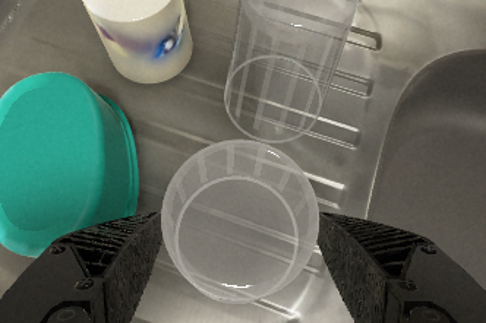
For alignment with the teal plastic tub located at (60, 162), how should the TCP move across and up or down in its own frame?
left 11.5 cm; up 1.0 cm

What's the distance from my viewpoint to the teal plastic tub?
23.6 cm

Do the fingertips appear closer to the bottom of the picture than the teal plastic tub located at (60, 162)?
yes

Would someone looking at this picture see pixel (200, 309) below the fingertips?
yes

